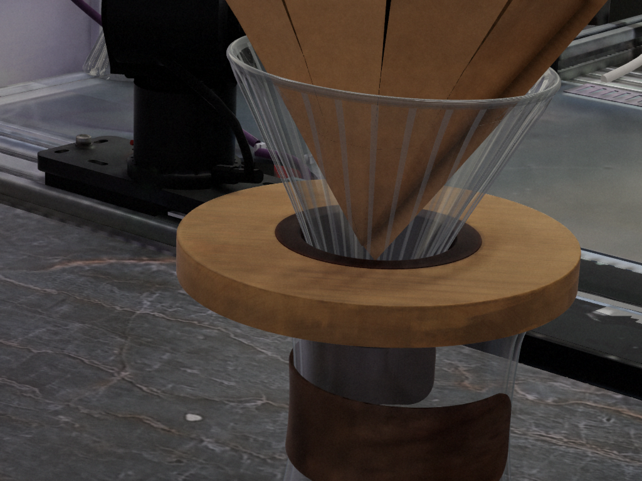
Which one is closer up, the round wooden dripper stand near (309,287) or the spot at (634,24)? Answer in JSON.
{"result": "round wooden dripper stand near (309,287)"}
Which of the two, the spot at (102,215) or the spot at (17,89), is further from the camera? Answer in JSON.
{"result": "spot at (17,89)"}
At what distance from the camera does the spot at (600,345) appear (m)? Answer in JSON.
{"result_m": 0.791}
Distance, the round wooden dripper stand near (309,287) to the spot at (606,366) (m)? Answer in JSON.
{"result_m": 0.372}
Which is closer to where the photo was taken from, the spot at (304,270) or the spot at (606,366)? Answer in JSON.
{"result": "spot at (304,270)"}
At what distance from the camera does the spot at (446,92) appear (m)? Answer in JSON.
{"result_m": 0.454}
